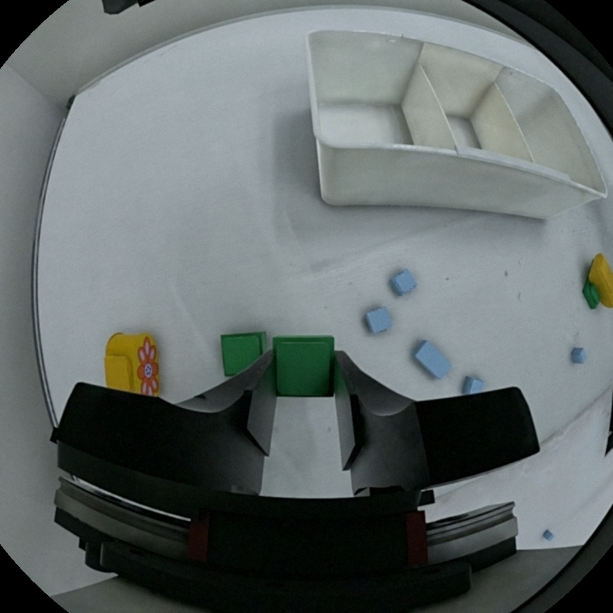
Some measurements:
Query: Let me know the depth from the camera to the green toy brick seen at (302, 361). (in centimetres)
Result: 13.1 cm
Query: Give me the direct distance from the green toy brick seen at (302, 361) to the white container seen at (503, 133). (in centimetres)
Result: 27.9 cm
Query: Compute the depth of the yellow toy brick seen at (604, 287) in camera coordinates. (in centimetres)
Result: 17.6 cm
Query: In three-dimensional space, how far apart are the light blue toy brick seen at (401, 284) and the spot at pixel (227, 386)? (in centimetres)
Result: 15.6 cm
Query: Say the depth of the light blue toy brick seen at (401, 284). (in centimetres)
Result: 19.9 cm
